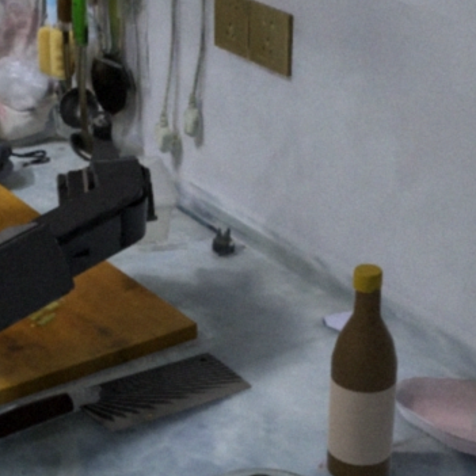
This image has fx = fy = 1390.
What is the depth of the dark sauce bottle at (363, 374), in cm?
145.2
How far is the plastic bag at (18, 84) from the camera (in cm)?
242.4
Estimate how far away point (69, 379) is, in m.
1.70
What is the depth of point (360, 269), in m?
1.44
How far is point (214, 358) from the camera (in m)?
1.75
